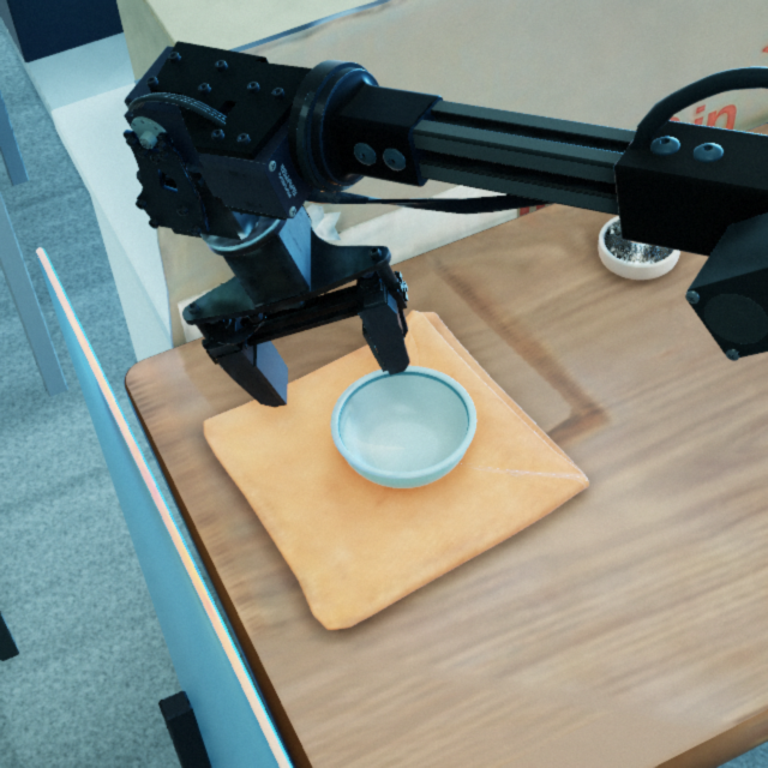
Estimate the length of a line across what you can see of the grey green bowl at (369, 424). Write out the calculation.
Physical span ≈ 7.1 cm
Edge pixels: (331, 427), (476, 427)
Span in the image = 476 − 331 = 145 px
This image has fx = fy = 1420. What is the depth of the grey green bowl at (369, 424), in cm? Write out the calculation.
Depth = focal length × physical span ÷ span in the image = 1420 × 7.1 ÷ 145 = 69.5 cm
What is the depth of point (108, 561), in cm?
154.4
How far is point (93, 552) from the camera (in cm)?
155.3
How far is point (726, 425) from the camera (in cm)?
72.1
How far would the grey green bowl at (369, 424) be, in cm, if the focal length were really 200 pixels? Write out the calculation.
Depth = focal length × physical span ÷ span in the image = 200 × 7.1 ÷ 145 = 9.8 cm
